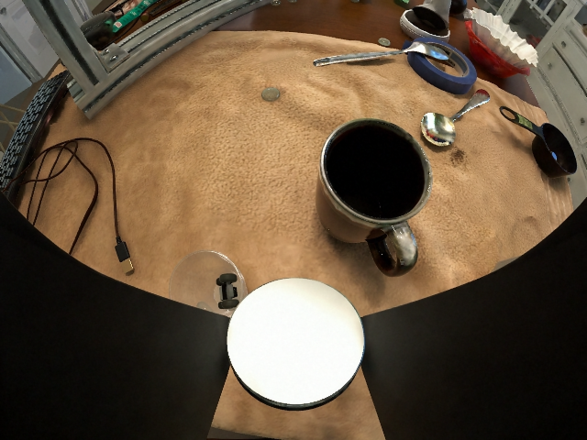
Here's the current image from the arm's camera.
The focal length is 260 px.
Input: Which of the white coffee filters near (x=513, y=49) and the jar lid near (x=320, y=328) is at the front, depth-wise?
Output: The jar lid is closer to the camera.
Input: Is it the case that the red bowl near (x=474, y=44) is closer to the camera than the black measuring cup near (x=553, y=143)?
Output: Nope
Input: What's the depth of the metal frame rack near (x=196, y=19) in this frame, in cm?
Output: 29.1 cm or so.
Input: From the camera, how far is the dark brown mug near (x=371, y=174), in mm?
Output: Depth: 217 mm.
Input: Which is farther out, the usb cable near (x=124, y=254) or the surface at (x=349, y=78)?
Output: My answer is the surface at (x=349, y=78).
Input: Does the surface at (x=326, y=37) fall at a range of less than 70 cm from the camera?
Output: Yep
